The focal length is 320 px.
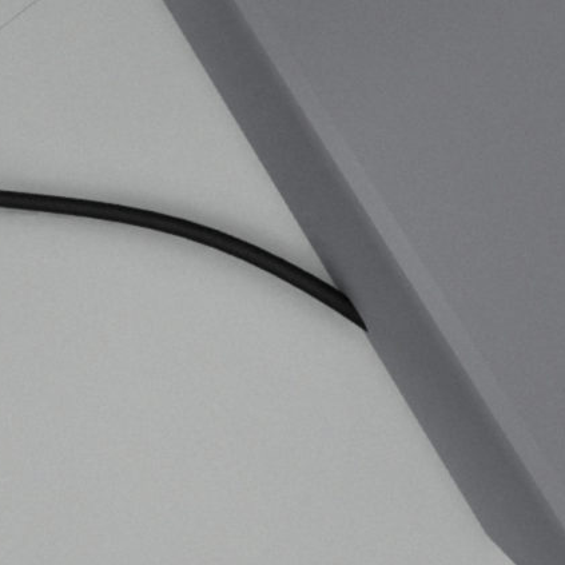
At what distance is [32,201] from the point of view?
103 mm

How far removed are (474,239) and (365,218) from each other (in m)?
0.019

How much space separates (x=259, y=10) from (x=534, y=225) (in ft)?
0.216

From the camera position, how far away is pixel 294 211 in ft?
0.369

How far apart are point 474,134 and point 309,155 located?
2.9 cm

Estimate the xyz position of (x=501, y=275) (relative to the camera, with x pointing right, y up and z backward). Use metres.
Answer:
(0.036, 0.000, -0.067)

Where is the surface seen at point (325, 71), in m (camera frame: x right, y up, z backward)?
(0.005, 0.040, -0.068)

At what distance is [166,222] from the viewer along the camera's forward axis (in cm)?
10.7

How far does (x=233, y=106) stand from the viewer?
111 millimetres

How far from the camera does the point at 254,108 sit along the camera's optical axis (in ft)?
0.300

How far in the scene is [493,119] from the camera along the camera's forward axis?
0.069m

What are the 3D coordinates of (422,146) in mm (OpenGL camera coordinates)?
(23, 24, -68)

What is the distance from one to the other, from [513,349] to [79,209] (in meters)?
0.127

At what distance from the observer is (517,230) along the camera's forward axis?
68 millimetres

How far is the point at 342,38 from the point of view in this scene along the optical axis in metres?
0.069

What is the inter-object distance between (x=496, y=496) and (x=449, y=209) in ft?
0.228

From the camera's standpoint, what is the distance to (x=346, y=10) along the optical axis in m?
0.070
